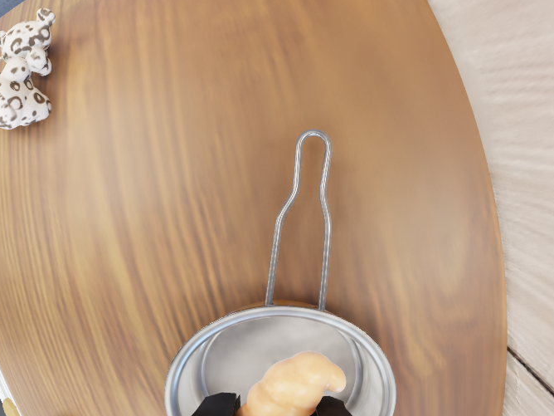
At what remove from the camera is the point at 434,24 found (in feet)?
0.469

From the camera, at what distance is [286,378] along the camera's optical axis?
9.5cm

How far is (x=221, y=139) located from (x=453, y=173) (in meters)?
0.118

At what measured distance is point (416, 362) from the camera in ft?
0.452

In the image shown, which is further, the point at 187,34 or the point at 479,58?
the point at 187,34

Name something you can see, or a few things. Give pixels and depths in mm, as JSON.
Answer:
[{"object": "white leopard spotted toy", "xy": [13, 95], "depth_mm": 113}, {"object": "croissant", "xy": [272, 403], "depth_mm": 92}]

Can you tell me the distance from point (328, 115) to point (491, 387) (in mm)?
190

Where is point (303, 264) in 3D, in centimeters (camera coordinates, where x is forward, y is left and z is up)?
(13.9, -1.2, -2.6)

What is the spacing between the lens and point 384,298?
5.46 inches

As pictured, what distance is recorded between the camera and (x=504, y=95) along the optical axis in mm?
113

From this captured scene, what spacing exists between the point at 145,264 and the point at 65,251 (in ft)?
0.170

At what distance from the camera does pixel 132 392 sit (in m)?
0.138

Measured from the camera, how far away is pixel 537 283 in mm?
111

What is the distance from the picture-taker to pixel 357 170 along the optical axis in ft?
0.461

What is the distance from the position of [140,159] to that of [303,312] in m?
0.104

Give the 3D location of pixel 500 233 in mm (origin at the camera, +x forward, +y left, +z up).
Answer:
(140, -124, -13)
